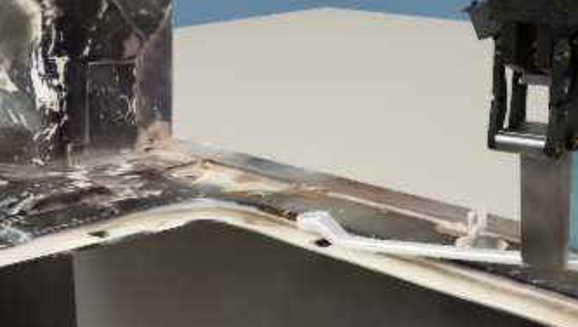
quick q: point (226, 303) farther from cam than the silver ring wrench at (323, 223)? True or false?
True.

checking depth order, point (349, 286) or point (561, 73) nearer the camera? Tell me briefly.
Of point (349, 286) and point (561, 73), the one in front from the camera's view is point (561, 73).

Farther one, point (485, 20) or point (188, 291)? Tell me briefly.
When point (485, 20) and point (188, 291) are compared by camera distance, the farther is point (188, 291).

